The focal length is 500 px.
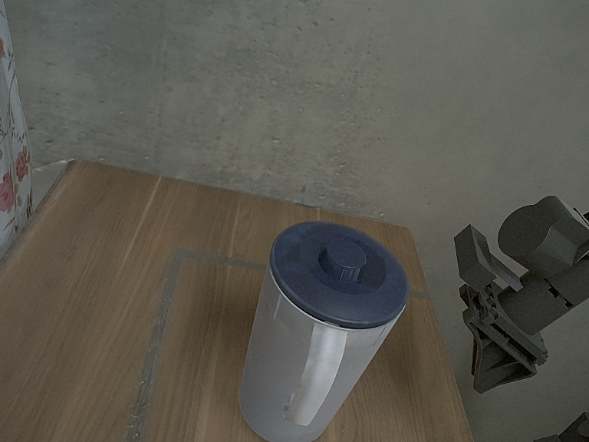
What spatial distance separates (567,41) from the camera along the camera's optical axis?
2.918ft

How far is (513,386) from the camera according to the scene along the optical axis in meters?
1.482

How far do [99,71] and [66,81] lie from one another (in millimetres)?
68

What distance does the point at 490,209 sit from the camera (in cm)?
110.4

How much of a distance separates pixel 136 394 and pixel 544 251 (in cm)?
52.1

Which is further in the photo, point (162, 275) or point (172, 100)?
point (172, 100)

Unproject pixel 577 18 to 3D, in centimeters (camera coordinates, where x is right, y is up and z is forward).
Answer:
(48.8, 34.9, 86.7)

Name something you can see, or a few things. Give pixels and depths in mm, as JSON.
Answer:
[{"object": "pitcher", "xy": [315, 371], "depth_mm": 474}, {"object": "blue lid", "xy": [370, 290], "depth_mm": 521}]

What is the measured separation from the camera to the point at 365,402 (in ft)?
2.432

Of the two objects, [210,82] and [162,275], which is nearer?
[162,275]

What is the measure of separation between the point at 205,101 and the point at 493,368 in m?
0.678

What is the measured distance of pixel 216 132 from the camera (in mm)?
995

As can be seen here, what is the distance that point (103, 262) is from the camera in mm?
828

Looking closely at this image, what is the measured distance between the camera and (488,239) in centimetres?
115.4

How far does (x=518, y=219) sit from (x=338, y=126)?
53.6 centimetres

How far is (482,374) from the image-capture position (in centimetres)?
58.8

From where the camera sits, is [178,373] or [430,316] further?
[430,316]

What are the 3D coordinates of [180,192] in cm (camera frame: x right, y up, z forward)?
(-23.3, 5.9, 102.9)
